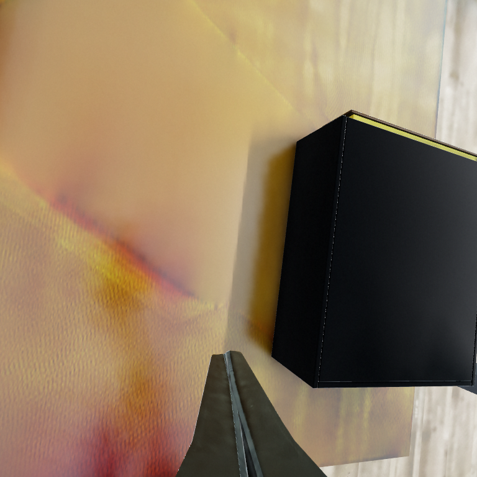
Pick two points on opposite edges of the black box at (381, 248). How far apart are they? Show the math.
Physical size ~ 25.5 cm
Edge pixels: (371, 387), (391, 123)
Size in pixels = sqrt((391 - 371)**2 + (387 - 123)**2) = 265 px
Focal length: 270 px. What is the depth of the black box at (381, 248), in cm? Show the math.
Depth = focal length * physical size / size in pixels = 270 * 25.5 / 265 = 26.0 cm
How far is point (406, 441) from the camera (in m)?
0.35
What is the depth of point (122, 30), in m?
0.25
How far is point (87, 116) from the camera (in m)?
0.24
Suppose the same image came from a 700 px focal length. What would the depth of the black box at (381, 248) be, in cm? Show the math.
Depth = focal length * physical size / size in pixels = 700 * 25.5 / 265 = 67.4 cm
